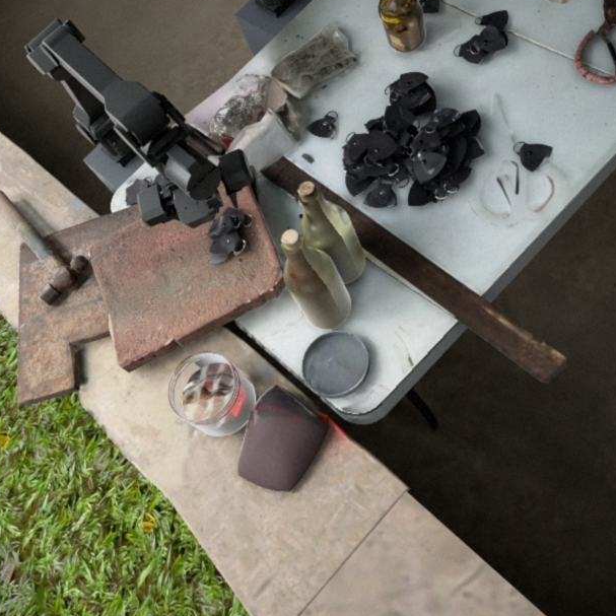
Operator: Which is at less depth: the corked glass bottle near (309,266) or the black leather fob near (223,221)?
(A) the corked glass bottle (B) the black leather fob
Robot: (A) the corked glass bottle
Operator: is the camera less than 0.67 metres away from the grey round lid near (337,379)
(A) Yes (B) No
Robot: (B) No
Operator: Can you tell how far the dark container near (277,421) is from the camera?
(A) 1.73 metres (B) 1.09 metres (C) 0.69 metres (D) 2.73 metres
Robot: (B) 1.09 metres
